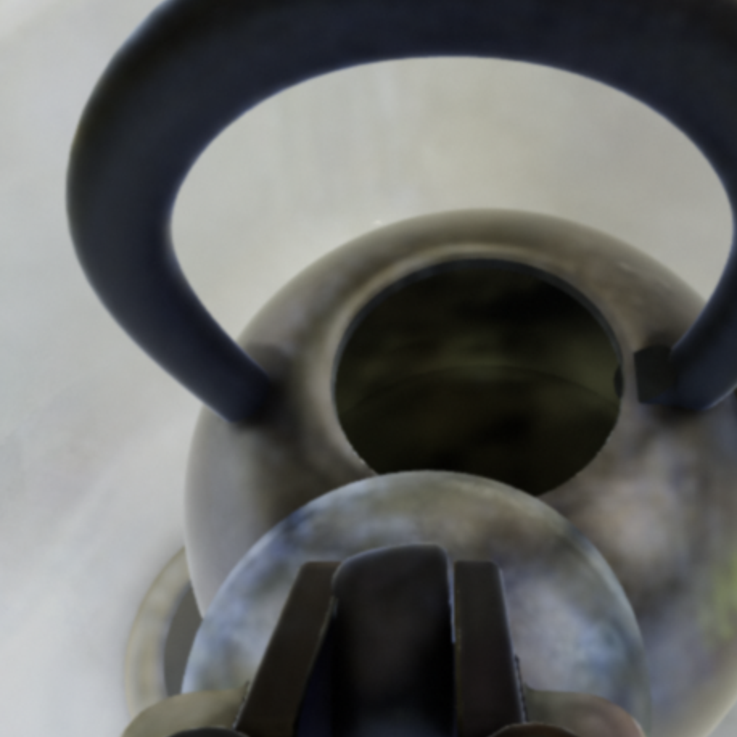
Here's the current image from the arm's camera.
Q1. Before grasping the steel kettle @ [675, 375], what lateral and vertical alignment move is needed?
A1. 60 millimetres to the right, 22 millimetres up.

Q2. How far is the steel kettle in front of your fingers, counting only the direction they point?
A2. 68 millimetres.

